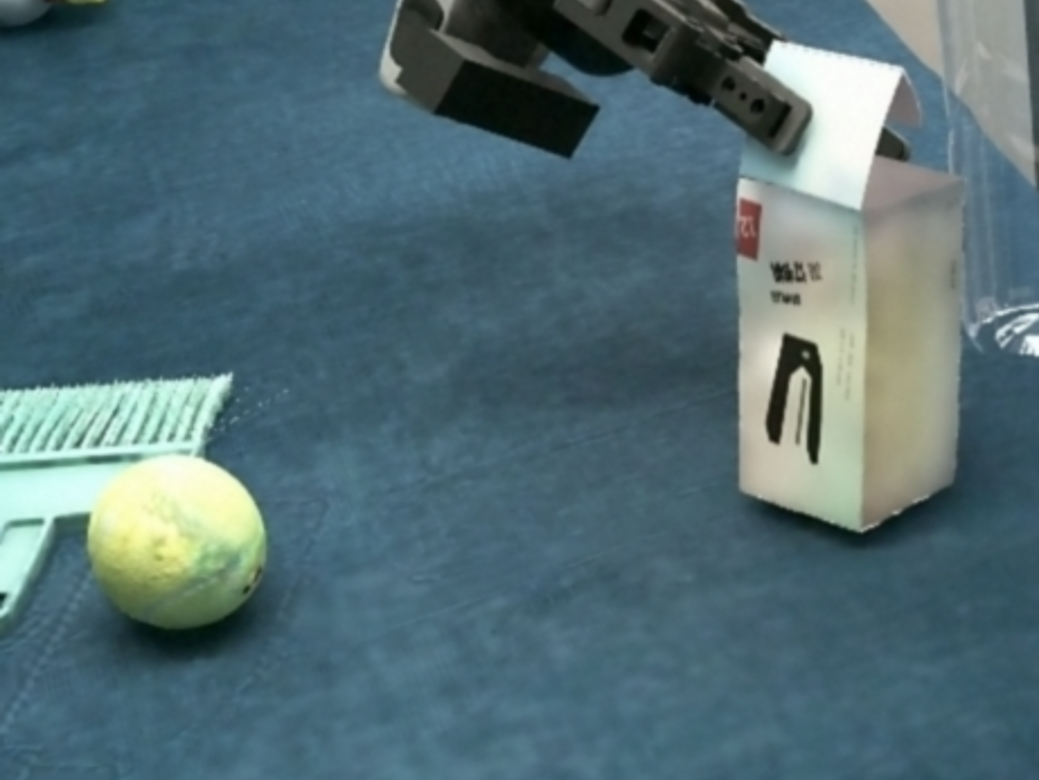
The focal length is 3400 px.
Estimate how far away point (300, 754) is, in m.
1.198
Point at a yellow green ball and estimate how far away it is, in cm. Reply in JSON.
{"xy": [185, 510], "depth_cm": 124.4}
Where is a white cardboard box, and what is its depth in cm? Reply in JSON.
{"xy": [868, 228], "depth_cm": 122.9}
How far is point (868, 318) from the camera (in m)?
1.243
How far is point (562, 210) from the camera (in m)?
1.574
